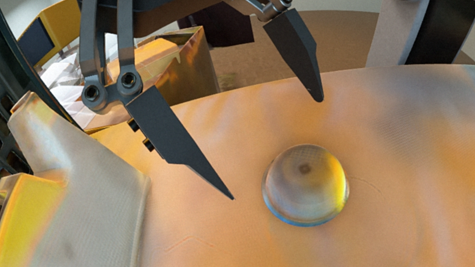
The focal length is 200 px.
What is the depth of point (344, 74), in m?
0.190
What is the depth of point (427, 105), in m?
0.142
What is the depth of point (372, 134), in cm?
13.6
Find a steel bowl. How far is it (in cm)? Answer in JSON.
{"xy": [294, 185], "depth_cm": 10.3}
